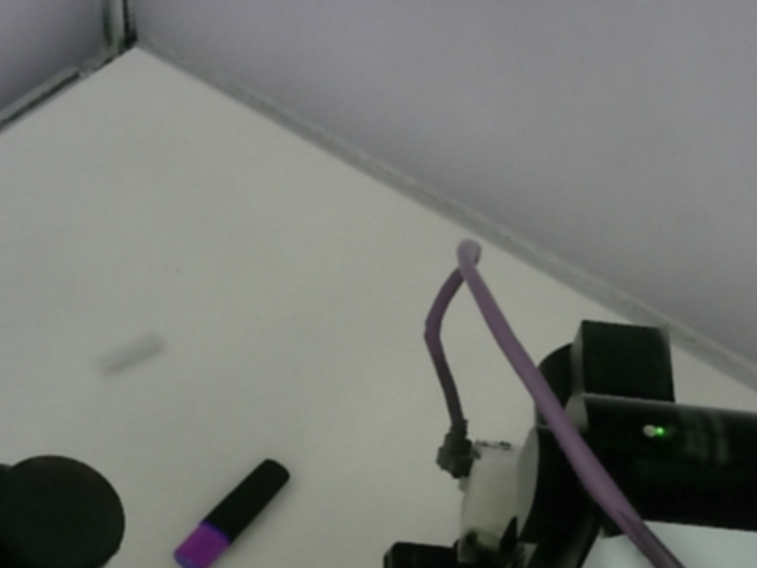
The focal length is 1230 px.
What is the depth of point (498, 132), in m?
1.069
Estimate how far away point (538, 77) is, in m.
1.008
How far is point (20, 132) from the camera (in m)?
1.122
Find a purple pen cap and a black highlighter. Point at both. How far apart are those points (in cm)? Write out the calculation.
Purple pen cap: at (202, 543), depth ≈ 85.5 cm
Black highlighter: at (256, 496), depth ≈ 88.6 cm
Gap across the image ≈ 4.4 cm
Depth gap = 88.6 - 85.5 = 3.1 cm
Distance = √(gap across the image² + depth gap²) = √(4.4² + 3.1²) = 5.4 cm
